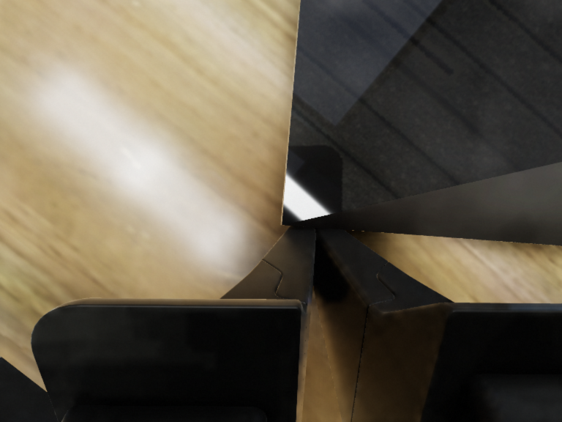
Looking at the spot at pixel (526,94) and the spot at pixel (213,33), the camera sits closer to the spot at pixel (526,94).
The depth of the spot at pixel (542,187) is 9.9 centimetres.
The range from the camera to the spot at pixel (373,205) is 9.8 centimetres.
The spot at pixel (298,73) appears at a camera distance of 9.6 centimetres.
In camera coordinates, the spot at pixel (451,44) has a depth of 9.6 centimetres.
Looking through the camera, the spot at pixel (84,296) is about 11.3 centimetres away.
